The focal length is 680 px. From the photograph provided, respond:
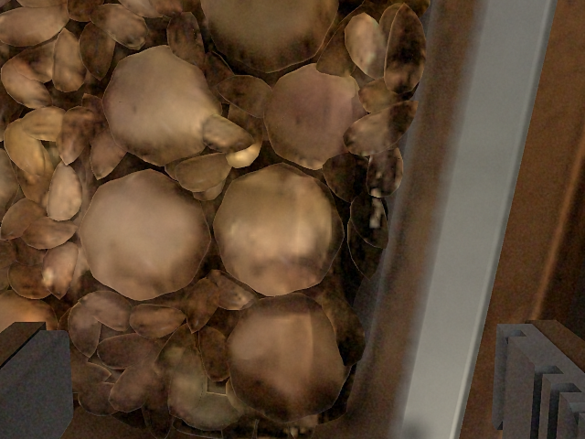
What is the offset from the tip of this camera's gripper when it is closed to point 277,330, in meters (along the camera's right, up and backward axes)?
(-0.005, -0.023, -0.169)

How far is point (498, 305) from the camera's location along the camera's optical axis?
0.297 meters

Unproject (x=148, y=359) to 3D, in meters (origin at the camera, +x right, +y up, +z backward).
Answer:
(-0.058, -0.056, -0.273)

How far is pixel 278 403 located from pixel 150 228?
0.257 ft

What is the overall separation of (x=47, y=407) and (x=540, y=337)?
0.053 metres

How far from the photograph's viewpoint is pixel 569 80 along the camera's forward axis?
27.6cm

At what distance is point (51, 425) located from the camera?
7.2 cm

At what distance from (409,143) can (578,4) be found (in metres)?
0.090

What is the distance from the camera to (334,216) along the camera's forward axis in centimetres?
24.4

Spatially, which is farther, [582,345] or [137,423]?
[137,423]

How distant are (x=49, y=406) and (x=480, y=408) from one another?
0.267 m

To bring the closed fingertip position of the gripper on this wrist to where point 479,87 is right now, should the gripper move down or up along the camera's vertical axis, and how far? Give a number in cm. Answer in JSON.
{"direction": "up", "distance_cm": 4.6}

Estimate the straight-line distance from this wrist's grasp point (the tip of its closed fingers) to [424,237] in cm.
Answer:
9.1

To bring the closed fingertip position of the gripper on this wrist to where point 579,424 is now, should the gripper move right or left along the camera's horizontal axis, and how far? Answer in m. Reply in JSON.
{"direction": "right", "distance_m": 0.024}

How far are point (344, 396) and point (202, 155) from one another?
0.353ft

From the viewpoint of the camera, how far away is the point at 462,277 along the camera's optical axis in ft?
0.511

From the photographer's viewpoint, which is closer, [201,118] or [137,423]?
[201,118]

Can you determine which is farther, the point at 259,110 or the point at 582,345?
the point at 259,110

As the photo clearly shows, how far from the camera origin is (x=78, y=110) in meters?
0.253

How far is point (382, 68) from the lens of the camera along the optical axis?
0.720ft

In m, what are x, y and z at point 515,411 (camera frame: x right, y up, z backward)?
(0.023, -0.020, -0.072)

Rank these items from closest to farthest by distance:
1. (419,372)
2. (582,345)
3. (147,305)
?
(582,345)
(419,372)
(147,305)

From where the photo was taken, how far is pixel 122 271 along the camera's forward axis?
0.248m

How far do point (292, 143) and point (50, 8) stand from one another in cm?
10.4

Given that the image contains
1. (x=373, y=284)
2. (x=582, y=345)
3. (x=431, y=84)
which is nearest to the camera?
(x=582, y=345)

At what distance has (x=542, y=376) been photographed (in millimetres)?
66

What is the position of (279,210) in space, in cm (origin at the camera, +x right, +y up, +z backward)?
(-0.5, 0.3, -23.4)
